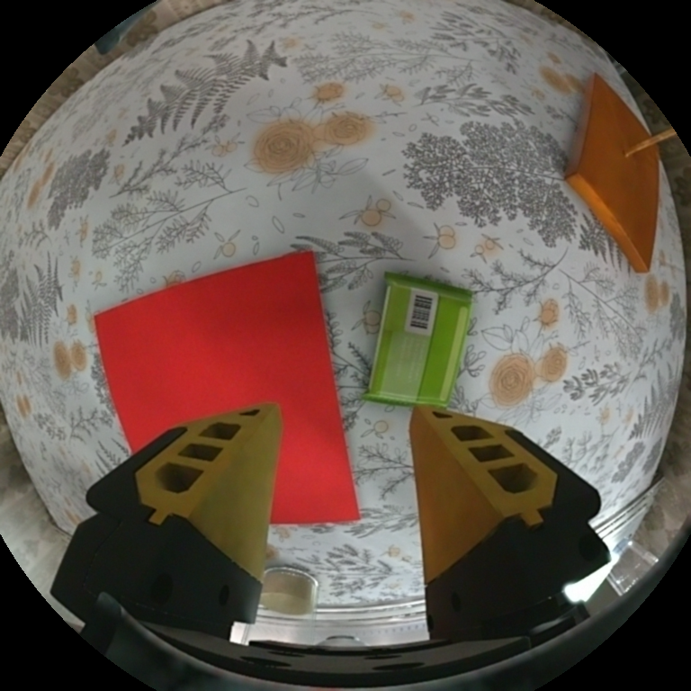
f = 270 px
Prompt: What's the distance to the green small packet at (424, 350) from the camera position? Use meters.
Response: That's 0.142 meters.

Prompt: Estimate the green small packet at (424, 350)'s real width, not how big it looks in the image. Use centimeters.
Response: Around 4.8 centimeters, I'd say.

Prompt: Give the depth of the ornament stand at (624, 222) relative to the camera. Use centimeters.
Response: It's roughly 12.1 centimeters from the lens.

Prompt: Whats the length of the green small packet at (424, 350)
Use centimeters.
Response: That's around 7.6 centimeters.

